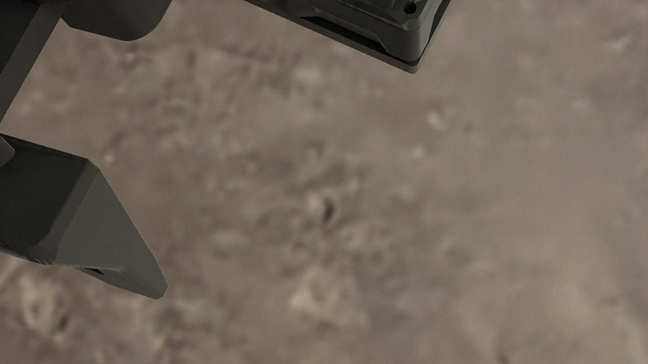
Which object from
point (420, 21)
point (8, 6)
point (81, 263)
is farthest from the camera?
point (81, 263)

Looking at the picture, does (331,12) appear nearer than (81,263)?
Yes

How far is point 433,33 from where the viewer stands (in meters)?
0.40

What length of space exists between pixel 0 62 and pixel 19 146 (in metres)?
0.03

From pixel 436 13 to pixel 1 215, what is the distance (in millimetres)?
91

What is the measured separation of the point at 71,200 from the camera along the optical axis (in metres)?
0.43

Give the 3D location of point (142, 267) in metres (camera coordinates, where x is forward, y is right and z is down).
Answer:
(0.486, -0.036, 0.017)

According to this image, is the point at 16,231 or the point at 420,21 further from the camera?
the point at 16,231

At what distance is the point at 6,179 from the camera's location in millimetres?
442

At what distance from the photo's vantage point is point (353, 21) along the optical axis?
0.39 m

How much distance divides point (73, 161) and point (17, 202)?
1.2 centimetres

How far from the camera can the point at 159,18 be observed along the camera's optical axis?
443 millimetres

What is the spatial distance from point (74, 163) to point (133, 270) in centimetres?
4.9

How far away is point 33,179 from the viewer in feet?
1.44

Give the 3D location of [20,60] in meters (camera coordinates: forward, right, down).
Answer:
(0.418, -0.051, -0.020)

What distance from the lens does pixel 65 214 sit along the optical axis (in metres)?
0.43

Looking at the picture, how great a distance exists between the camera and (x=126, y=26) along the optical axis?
440mm

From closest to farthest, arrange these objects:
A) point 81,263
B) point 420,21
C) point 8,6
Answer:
point 420,21 → point 8,6 → point 81,263

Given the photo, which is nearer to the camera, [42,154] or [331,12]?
[331,12]

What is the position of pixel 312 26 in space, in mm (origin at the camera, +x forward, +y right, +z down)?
(400, -2, -25)

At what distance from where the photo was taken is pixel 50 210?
17.10 inches
